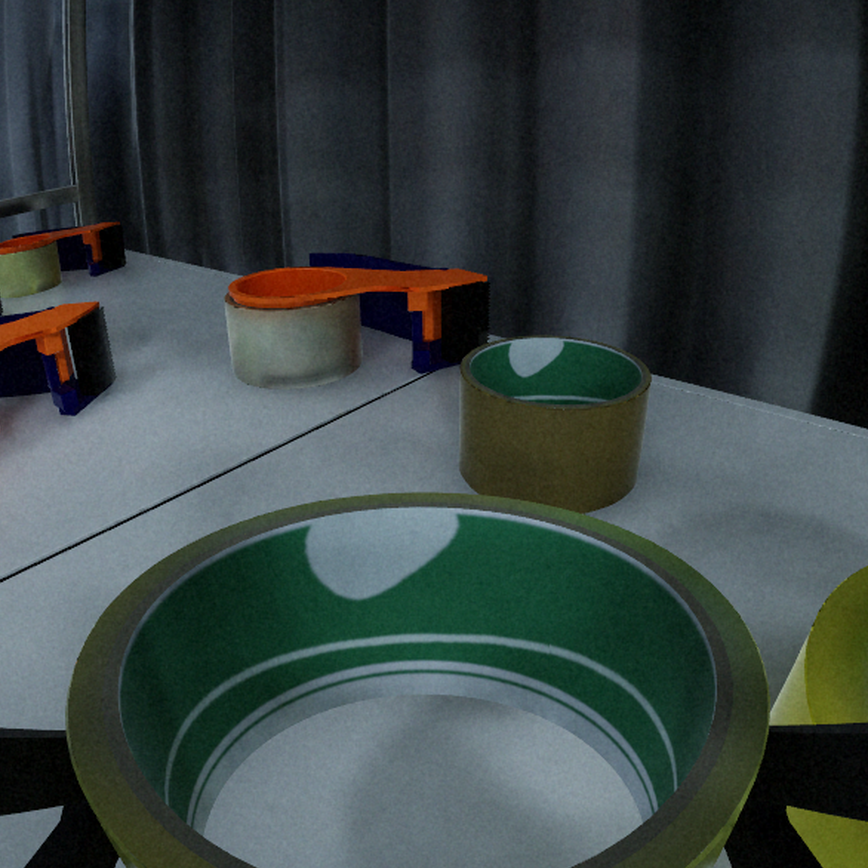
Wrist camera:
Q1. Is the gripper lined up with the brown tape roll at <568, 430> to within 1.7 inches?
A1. No.

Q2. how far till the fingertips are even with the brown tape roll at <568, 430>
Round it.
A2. About 0.16 meters.

